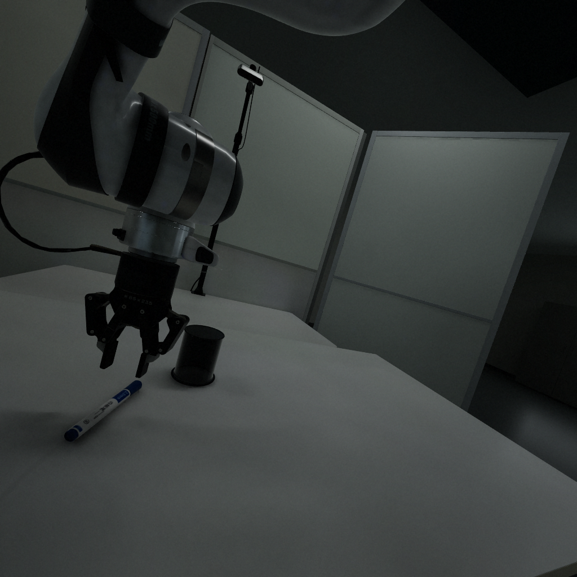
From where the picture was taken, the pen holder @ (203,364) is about 52.4 cm away.
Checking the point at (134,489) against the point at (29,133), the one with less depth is the point at (134,489).
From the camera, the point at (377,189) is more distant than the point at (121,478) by 136.5 cm.
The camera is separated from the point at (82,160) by 21.0 cm.
